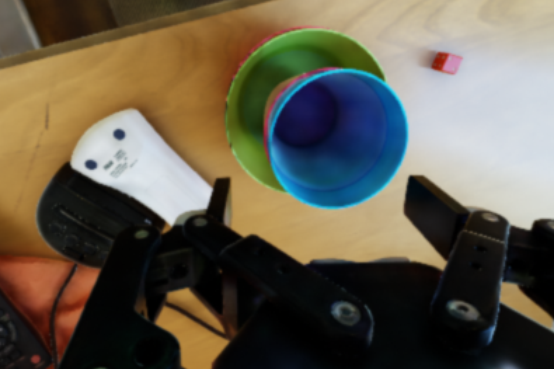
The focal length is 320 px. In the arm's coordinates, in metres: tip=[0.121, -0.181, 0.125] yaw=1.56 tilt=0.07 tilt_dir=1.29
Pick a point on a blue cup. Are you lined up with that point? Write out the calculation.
Blue cup: pixel (314, 121)
Where the gripper would land: (285, 134)
Error right in the image ≈ 0.023 m
Error up in the image ≈ 0.010 m
Image right, in the arm's axes = (cos(yaw), sin(yaw)) = (cos(1.56), sin(1.56)) = (0.011, 1.000)
Image up, in the arm's axes = (-sin(yaw), cos(yaw)) = (-1.000, 0.011)
Move = error right × image right + error up × image up = 0.023 × (0.011, 1.000) + 0.010 × (-1.000, 0.011) = (-0.010, 0.023) m
New position = tip + move = (0.121, -0.181) + (-0.010, 0.023) = (0.111, -0.158) m
Distance to move = √((-0.010)² + 0.023²) = 0.025 m
Lined up (within 0.02 m)? 0.025 ≥ 0.02, so no
